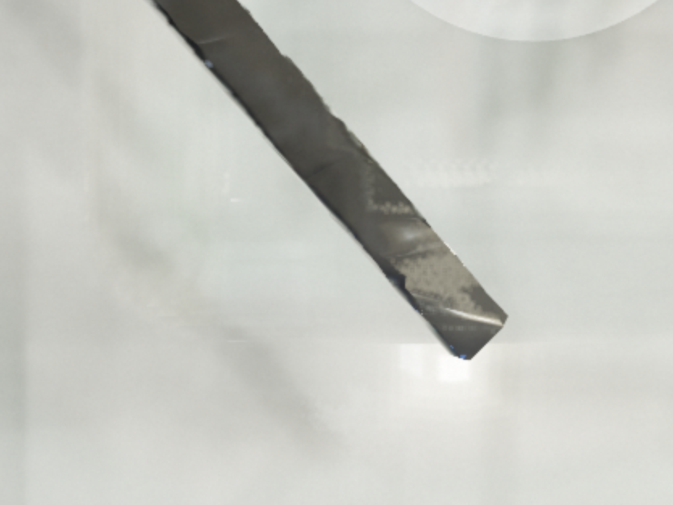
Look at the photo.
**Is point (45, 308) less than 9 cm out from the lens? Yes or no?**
no

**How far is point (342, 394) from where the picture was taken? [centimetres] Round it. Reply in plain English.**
Around 19 cm.

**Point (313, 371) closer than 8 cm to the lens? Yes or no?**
no

